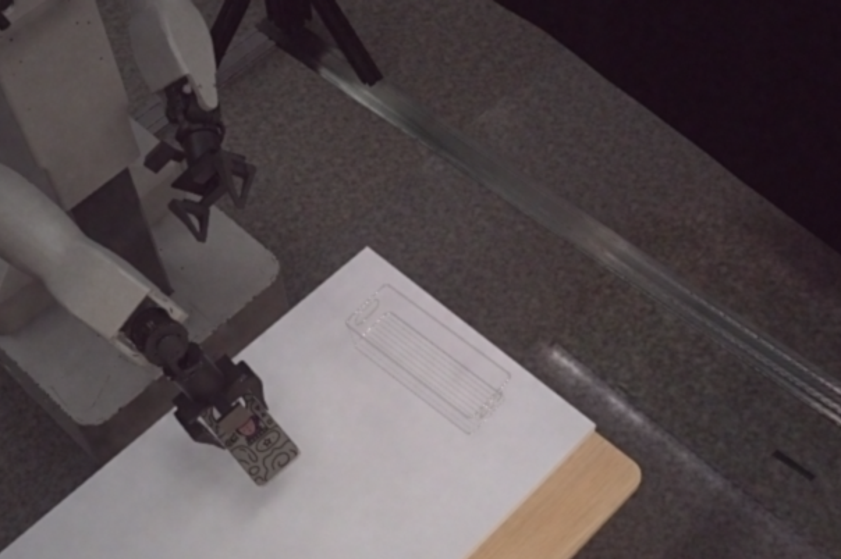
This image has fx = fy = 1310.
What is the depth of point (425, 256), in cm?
286.3
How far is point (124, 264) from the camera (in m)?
1.774
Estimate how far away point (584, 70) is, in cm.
313.2
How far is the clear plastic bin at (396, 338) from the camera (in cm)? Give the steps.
Actual size: about 26.3 cm
Edges: (361, 306), (495, 409)
Size in the image = sqrt((495 - 361)^2 + (409 - 306)^2) = 169 px
Depth = focal length * actual size / size in the image = 1310 * 26.3 / 169 = 203.9 cm
